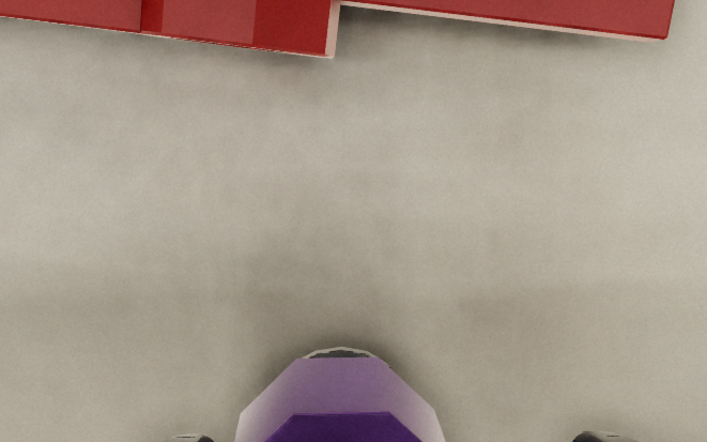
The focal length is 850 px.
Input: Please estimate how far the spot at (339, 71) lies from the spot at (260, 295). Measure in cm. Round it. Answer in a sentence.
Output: I'd say 3 cm.
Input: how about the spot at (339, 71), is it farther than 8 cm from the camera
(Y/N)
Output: Y.
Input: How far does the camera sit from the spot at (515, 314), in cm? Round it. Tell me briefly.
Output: 12 cm, roughly.
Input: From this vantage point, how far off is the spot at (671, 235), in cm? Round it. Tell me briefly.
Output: Depth: 11 cm.
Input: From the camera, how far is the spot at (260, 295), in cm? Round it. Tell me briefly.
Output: About 11 cm.
